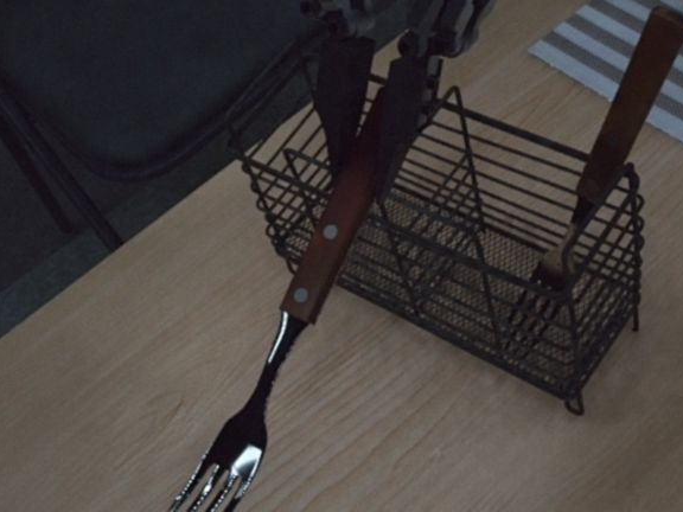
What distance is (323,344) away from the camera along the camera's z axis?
609mm

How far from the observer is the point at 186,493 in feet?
1.244

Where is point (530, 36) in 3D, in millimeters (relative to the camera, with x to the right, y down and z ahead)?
(135, -157, 725)

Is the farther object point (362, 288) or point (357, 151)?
point (362, 288)

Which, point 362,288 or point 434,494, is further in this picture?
point 362,288

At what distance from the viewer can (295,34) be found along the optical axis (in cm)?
105.5

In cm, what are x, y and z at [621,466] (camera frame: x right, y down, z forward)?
(14.5, 10.9, 52.6)

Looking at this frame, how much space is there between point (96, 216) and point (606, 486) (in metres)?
0.806

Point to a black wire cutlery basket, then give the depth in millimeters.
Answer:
(416, 320), 564 millimeters

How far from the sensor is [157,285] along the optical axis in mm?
663

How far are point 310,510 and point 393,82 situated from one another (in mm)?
274

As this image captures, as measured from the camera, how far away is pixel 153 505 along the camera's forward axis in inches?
22.44

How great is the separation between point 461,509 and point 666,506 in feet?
0.337

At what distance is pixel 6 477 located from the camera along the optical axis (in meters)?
0.602

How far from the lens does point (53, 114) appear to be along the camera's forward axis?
1063 millimetres

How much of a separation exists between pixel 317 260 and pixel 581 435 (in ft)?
0.739

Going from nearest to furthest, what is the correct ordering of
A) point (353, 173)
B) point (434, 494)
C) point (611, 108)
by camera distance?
point (353, 173), point (611, 108), point (434, 494)

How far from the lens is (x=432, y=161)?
26.59 inches
